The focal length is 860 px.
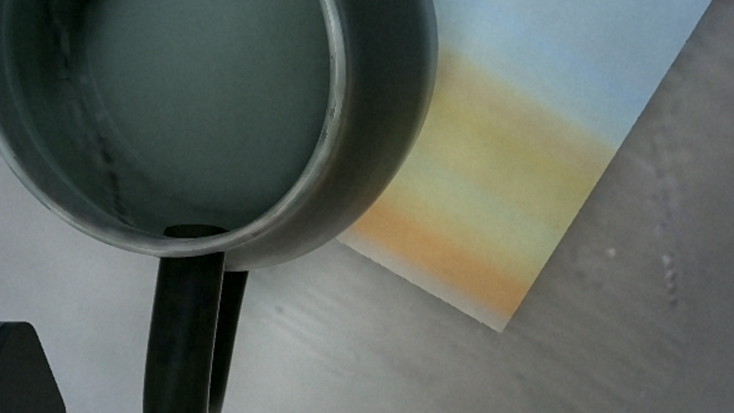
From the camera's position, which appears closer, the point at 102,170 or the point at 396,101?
the point at 396,101

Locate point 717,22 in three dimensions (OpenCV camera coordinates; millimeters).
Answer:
(83, -44, 202)

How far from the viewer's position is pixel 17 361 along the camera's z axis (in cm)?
9.5

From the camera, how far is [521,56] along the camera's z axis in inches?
7.98

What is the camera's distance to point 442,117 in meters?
0.207

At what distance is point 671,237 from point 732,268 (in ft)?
0.059

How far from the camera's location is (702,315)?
21.8 centimetres

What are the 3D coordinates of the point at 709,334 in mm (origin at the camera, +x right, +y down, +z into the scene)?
(89, 33, 219)

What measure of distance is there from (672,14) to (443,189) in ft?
0.221

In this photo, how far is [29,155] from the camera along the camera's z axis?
0.471ft

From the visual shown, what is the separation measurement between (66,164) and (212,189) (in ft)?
0.117

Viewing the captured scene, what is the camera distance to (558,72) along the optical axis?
0.203m

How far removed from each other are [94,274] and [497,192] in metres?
0.105

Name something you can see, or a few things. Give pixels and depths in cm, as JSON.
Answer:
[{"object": "black pitcher", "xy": [331, 73], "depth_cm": 13.4}]

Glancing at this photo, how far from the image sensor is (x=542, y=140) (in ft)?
0.678

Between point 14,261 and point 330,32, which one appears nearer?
point 330,32

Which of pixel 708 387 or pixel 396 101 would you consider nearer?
pixel 396 101

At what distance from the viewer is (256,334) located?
22.6 centimetres
